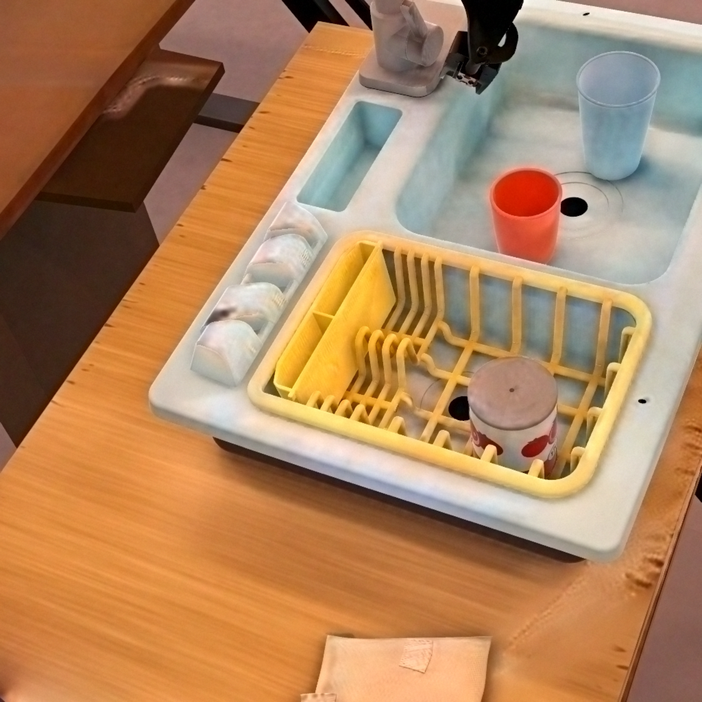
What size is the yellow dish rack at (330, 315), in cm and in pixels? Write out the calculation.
True size ≈ 18.7 cm
Edge pixels: (296, 304), (621, 407)
Apparent size = √((621 - 296)² + (407 - 304)²) = 341 px
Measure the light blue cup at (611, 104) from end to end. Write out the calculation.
True size ≈ 8.0 cm
Edge pixels: (593, 175), (625, 51)
Apparent size = √((625 - 593)² + (175 - 51)²) = 128 px
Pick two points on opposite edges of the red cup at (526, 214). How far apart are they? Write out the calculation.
True size ≈ 4.1 cm
Edge pixels: (491, 211), (559, 218)
Apparent size = √((559 - 491)² + (218 - 211)²) = 68 px
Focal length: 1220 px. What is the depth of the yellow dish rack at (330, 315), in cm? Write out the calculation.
Depth = focal length · true size / apparent size = 1220 · 18.7 / 341 = 66.9 cm
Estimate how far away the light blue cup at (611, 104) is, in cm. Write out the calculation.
Depth = focal length · true size / apparent size = 1220 · 8.0 / 128 = 76.2 cm
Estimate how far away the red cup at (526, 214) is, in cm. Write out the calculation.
Depth = focal length · true size / apparent size = 1220 · 4.1 / 68 = 73.6 cm
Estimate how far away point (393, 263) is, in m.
0.72
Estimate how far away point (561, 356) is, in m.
0.71
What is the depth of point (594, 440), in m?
0.60
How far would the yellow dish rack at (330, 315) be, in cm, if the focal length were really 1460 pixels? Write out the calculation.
Depth = focal length · true size / apparent size = 1460 · 18.7 / 341 = 80.1 cm
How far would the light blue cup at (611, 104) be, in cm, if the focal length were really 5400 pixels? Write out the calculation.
Depth = focal length · true size / apparent size = 5400 · 8.0 / 128 = 337.5 cm
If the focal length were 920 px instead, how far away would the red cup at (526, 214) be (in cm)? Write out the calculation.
Depth = focal length · true size / apparent size = 920 · 4.1 / 68 = 55.5 cm
